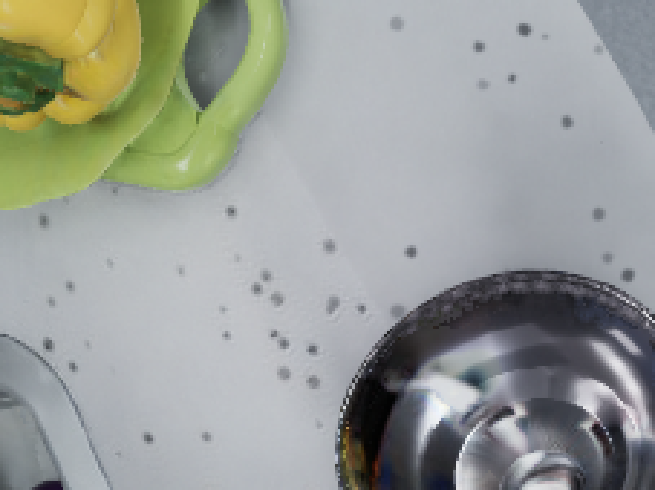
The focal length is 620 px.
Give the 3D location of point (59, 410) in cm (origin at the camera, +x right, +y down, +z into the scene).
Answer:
(-7.3, 4.6, 15.4)

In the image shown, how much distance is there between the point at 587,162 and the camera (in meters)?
0.135

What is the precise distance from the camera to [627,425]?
12.5 cm

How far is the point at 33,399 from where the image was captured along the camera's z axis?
0.154 meters

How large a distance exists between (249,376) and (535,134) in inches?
3.52

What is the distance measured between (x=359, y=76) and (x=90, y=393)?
0.107m

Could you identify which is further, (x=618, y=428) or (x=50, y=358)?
(x=50, y=358)

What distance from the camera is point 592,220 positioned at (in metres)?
0.135

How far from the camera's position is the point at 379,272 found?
142 millimetres

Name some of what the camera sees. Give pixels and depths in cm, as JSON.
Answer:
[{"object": "silver pot lid", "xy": [460, 439], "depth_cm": 12.9}]

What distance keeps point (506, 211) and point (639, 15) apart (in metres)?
0.645

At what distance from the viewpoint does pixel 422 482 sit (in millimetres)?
132

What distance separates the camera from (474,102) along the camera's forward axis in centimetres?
13.8

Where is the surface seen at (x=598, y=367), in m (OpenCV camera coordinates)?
(0.059, 0.029, 0.126)

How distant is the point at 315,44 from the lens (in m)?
0.143

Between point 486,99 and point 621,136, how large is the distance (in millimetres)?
34
